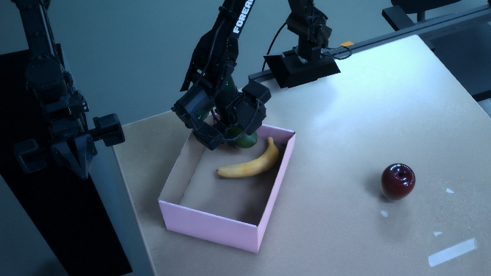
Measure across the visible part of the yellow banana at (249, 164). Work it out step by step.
Actual size ≈ 13.2 cm
Endpoints: (229, 177), (277, 147)
Size in the image = √((277 − 229)² + (177 − 147)²) = 57 px
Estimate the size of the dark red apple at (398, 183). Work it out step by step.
Actual size ≈ 8.1 cm
Endpoints: (398, 163), (398, 200)
Size in the image = 200 − 163 = 37 px
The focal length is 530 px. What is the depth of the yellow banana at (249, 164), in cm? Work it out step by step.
Depth = focal length × actual size ÷ size in the image = 530 × 13.2 ÷ 57 = 122.7 cm
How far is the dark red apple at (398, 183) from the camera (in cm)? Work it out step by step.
Depth = focal length × actual size ÷ size in the image = 530 × 8.1 ÷ 37 = 116.0 cm
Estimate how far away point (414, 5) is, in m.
2.190
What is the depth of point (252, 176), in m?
1.233
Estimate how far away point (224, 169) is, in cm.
120.6
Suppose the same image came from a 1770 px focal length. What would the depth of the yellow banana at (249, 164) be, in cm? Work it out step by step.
Depth = focal length × actual size ÷ size in the image = 1770 × 13.2 ÷ 57 = 409.9 cm
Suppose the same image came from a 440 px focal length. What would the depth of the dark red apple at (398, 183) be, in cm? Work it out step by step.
Depth = focal length × actual size ÷ size in the image = 440 × 8.1 ÷ 37 = 96.3 cm
